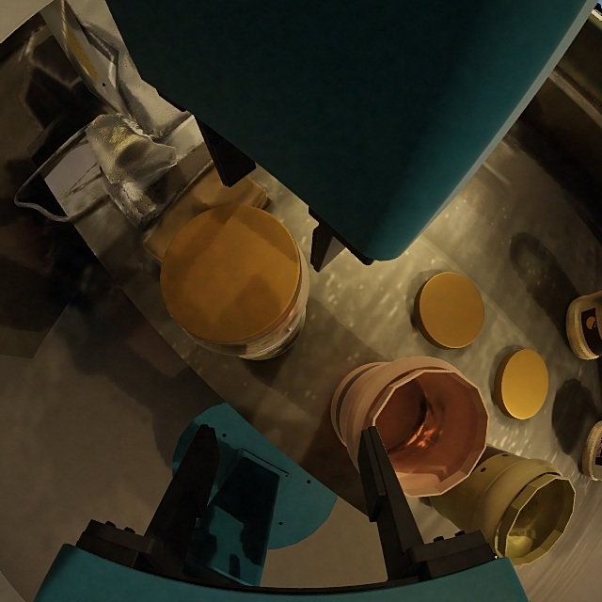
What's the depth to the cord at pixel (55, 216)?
36 centimeters
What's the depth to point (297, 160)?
6 centimeters
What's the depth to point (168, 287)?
17 centimeters
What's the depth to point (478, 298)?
31 centimeters
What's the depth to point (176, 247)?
18 centimeters
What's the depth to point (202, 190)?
33 centimeters
